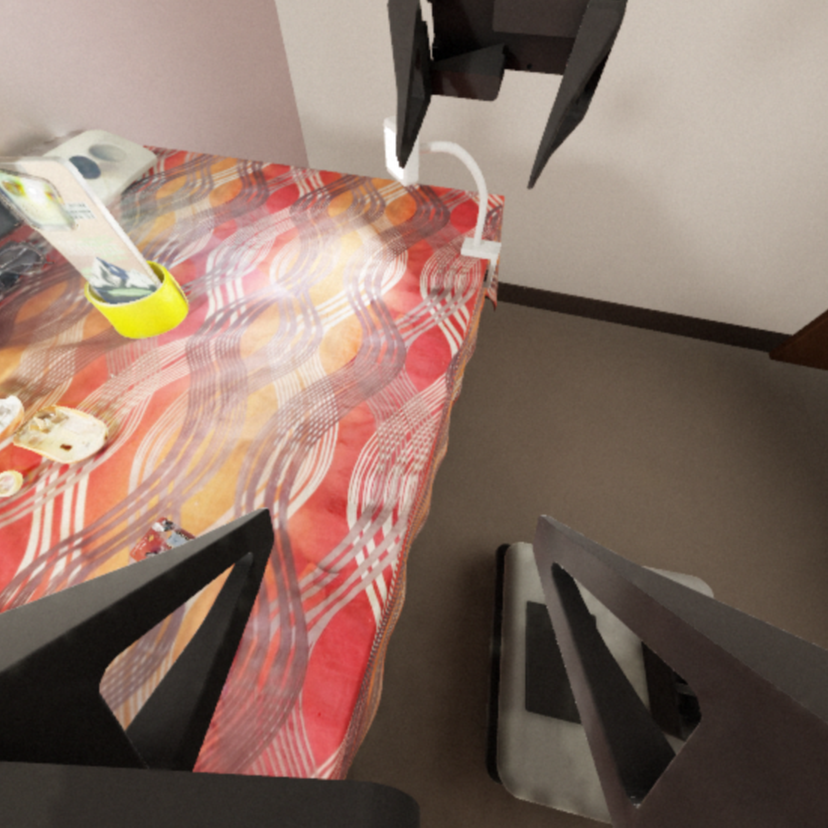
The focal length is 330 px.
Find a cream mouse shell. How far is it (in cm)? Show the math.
Location: (45, 426)
Opposite edges: (52, 460), (70, 408)
Apparent span = sqrt((70 - 52)^2 + (460 - 408)^2) = 55 px
Actual span ≈ 5.7 cm
Depth = focal length * actual span / apparent span = 330 * 5.7 / 55 = 34.2 cm
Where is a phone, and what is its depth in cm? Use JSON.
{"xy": [68, 228], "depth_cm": 33.5}
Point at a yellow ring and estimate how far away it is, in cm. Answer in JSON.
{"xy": [128, 322], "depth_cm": 40.5}
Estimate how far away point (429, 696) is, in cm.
82.7
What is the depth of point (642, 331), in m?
1.432
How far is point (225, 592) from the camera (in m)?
0.095
